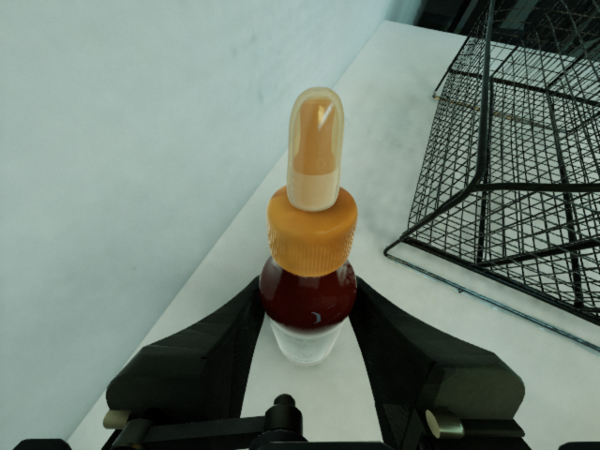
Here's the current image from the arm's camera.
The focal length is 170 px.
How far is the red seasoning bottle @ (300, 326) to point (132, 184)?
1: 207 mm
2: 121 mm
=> 2
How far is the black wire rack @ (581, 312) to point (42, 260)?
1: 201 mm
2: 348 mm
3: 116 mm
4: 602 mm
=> 2
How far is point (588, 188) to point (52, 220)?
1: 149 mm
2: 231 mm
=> 2
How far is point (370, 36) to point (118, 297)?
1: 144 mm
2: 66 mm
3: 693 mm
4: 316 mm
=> 3
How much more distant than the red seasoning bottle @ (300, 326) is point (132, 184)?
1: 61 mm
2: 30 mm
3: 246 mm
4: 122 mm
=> 2
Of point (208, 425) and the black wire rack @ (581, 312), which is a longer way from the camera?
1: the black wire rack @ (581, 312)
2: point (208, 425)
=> 1
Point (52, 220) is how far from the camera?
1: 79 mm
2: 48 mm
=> 1
